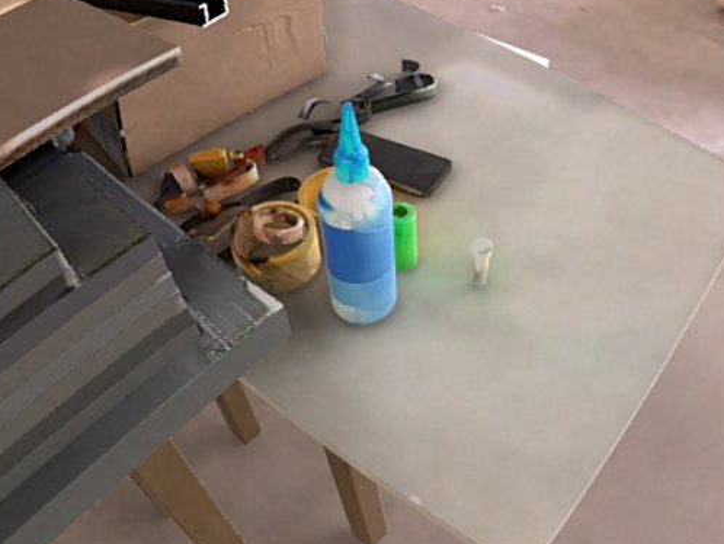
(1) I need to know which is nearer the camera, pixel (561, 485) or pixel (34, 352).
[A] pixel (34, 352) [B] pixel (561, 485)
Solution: A
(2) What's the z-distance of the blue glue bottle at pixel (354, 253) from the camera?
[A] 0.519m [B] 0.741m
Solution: A
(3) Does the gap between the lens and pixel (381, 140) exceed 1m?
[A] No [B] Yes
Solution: A
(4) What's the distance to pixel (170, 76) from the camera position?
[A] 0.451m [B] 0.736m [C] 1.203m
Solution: B
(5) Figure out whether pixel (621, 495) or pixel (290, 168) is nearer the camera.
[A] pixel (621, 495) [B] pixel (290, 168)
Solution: B
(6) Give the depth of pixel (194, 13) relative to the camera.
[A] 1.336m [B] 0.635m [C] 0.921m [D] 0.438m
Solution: B
